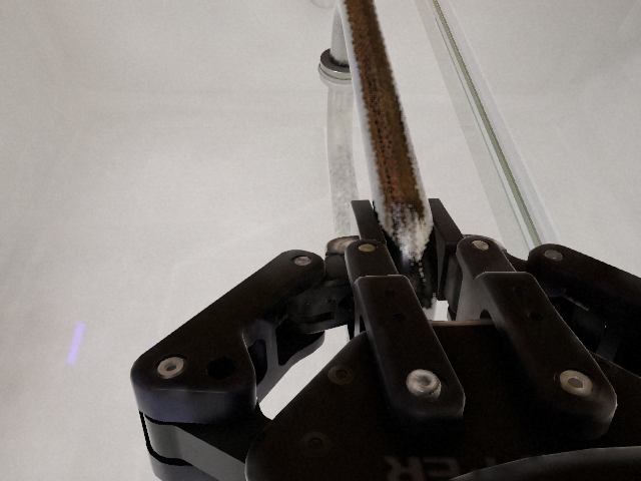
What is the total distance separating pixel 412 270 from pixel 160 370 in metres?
0.081

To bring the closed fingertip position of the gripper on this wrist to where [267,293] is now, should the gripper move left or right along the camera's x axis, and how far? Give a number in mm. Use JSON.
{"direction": "left", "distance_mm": 40}

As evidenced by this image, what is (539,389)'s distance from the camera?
0.243 ft

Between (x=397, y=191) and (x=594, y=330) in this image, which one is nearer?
(x=594, y=330)

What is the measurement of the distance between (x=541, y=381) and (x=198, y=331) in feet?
0.211

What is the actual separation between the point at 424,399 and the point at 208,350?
41 mm

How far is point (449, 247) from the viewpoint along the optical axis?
135 millimetres

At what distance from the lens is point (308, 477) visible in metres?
0.067

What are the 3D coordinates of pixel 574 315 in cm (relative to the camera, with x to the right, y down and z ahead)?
(7.0, 2.1, 12.4)

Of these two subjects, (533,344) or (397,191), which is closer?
(533,344)

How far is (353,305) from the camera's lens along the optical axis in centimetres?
12.7

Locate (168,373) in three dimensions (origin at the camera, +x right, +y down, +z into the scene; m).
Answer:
(-0.027, 0.024, 0.081)

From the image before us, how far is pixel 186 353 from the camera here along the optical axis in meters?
0.086

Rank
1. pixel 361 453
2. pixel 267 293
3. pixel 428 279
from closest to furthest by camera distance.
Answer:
pixel 361 453, pixel 267 293, pixel 428 279

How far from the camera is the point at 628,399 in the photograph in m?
0.080

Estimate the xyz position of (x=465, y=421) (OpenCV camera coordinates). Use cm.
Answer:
(2.4, 3.0, 7.6)

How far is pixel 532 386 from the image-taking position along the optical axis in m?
0.077

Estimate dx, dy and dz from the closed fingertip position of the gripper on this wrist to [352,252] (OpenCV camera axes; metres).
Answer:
(-0.019, 0.010, -0.049)

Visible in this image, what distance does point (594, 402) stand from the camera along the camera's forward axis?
70 mm

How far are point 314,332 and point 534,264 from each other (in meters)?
0.062

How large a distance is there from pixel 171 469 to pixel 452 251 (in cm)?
9.3

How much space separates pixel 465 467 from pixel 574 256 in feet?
0.250

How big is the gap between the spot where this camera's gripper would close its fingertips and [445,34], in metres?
0.220

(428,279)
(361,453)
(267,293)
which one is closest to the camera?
(361,453)

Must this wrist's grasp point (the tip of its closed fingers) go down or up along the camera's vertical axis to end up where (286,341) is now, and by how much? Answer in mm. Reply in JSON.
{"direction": "down", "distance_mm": 35}

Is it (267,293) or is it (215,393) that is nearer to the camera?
(215,393)

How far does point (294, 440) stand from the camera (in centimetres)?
7.3
